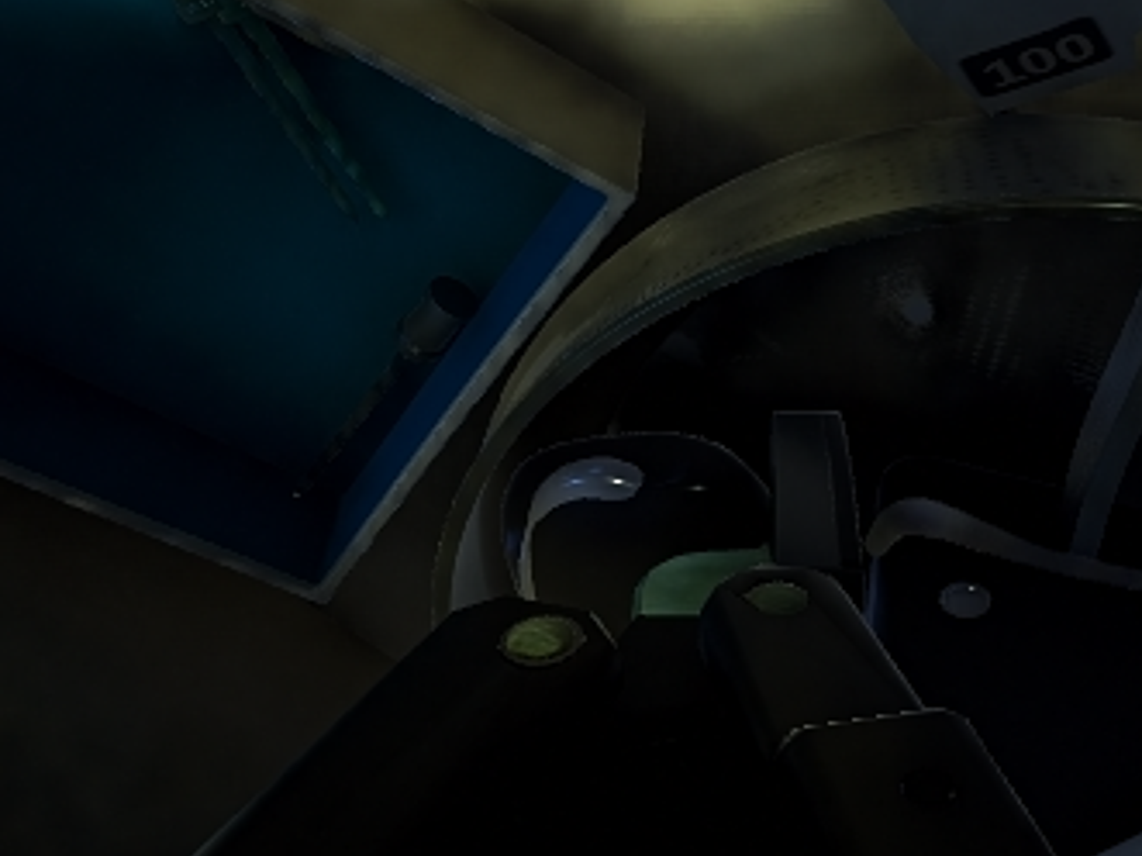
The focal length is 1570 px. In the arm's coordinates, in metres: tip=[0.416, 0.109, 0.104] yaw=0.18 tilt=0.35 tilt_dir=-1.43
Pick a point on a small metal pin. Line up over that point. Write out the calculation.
Small metal pin: at (429, 333)
Going straight down, the gripper lands at: (1008, 381)
Gap right in the picture ≈ -0.064 m
Gap up in the picture ≈ 0.010 m
Picture right, in the arm's axes = (cos(yaw), sin(yaw)) = (cos(0.18), sin(0.18)) = (0.984, 0.179)
Picture up, in the arm's axes = (-sin(yaw), cos(yaw)) = (-0.179, 0.984)
Move = gap right × picture right + gap up × picture up = -0.064 × (0.984, 0.179) + 0.010 × (-0.179, 0.984) = (-0.065, -0.002) m
Goal = tip + move = (0.416, 0.109) + (-0.065, -0.002) = (0.351, 0.107) m
Length of the move = √((-0.065)² + (-0.002)²) = 0.065 m
Lined up before the move (within 0.02 m)? 0.065 ≥ 0.02, so no
